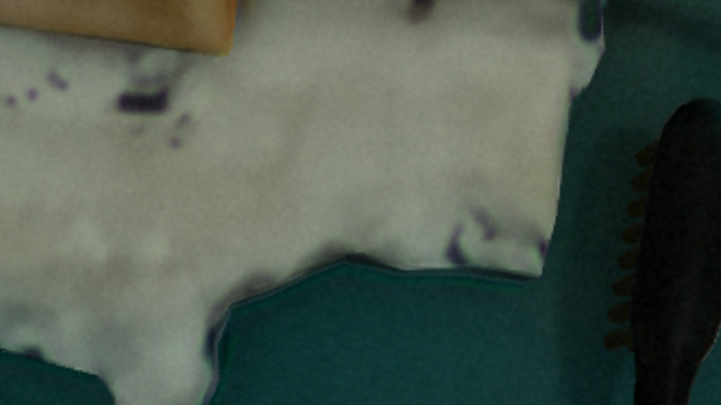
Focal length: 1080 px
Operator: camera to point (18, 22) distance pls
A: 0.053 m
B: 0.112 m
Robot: B
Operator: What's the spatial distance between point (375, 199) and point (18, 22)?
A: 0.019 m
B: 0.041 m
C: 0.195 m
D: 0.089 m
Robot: B
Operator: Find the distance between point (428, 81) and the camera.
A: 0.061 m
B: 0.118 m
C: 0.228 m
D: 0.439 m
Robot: B
